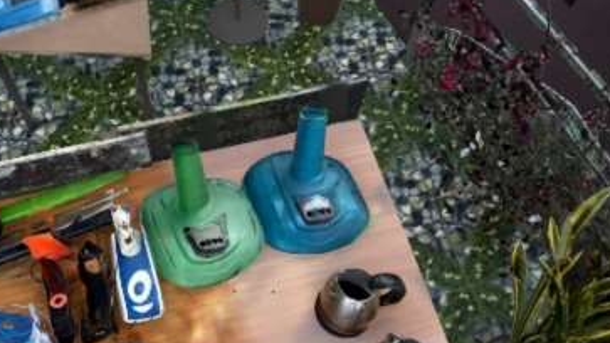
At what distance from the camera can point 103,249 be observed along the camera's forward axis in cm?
179.7

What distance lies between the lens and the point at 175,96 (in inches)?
115.44

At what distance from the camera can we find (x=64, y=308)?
65.07 inches

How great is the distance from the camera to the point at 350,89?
193.1 centimetres

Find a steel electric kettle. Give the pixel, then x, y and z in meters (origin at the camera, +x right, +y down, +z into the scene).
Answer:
(345, 318), at (0.108, 0.395, 1.667)

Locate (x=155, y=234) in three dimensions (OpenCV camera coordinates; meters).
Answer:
(-0.438, 0.185, 1.786)

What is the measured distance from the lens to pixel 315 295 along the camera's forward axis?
5.874 ft

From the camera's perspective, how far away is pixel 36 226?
1776 millimetres

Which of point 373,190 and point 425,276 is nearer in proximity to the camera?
point 373,190

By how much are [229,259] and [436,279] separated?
1.145 meters

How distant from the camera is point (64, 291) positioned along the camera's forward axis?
1.676 meters

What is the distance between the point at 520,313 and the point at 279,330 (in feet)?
2.312

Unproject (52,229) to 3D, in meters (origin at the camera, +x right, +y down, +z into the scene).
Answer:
(-0.736, 0.169, 1.764)

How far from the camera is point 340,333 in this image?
171.6 centimetres

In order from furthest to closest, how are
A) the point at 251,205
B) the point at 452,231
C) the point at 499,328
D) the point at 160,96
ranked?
the point at 160,96 > the point at 452,231 > the point at 499,328 > the point at 251,205

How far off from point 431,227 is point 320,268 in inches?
40.14

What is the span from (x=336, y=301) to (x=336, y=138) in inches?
24.72

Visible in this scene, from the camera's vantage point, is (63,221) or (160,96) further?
(160,96)
